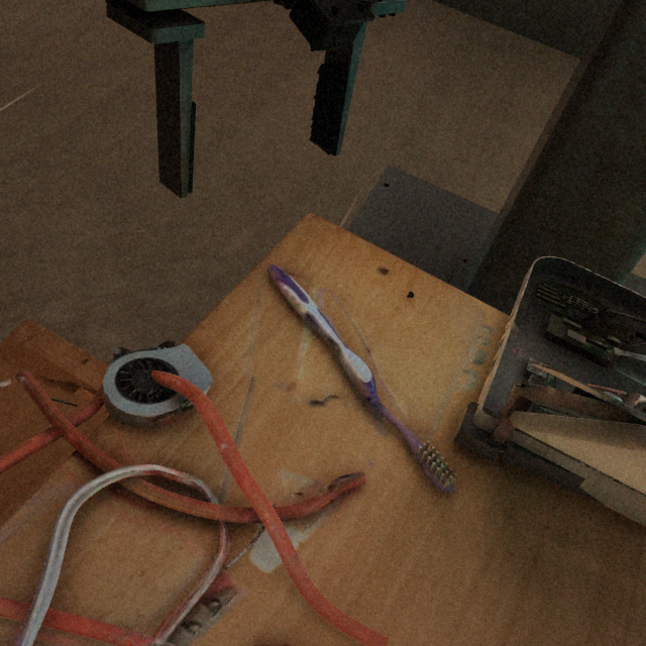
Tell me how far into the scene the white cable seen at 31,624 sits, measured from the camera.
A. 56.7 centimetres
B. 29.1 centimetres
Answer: B.
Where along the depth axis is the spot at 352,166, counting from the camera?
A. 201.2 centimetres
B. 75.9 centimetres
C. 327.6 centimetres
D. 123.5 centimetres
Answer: A.
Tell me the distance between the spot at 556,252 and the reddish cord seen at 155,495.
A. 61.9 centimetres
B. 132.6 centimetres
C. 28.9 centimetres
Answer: A.
